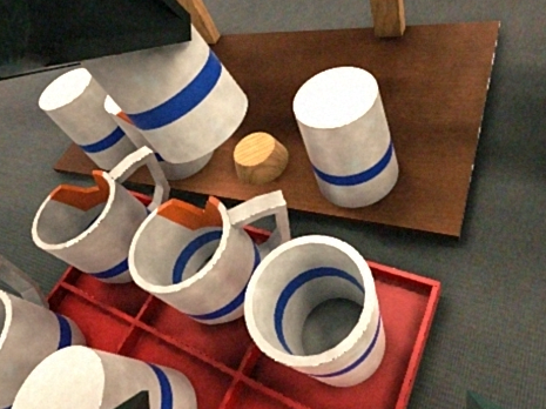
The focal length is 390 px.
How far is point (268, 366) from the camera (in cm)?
20.6
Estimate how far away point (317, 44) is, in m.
0.34
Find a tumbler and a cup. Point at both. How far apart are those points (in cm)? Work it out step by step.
Tumbler: pixel (187, 126), depth ~ 16.8 cm
Cup: pixel (100, 245), depth ~ 22.5 cm
Offset in the image plane ~ 8.8 cm
Depth offset = 22.5 - 16.8 = 5.7 cm
Total distance = sqrt(offset in the image plane**2 + depth offset**2) = sqrt(8.8**2 + 5.7**2) = 10.5 cm
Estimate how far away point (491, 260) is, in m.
0.21
